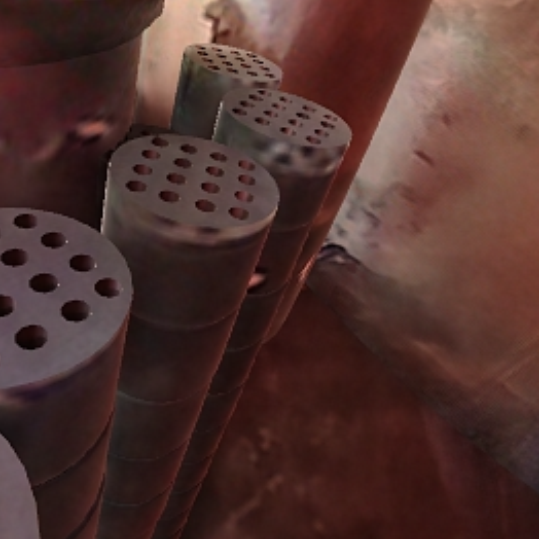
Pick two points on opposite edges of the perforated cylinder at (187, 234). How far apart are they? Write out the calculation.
Actual span ≈ 12.1 cm
Opposite edges: (178, 326), (198, 138)
Span in the image = √((198 − 178)² + (326 − 138)²) = 189 px
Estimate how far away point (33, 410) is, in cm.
16.5
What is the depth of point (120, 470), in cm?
37.2
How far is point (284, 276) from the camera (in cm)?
39.8
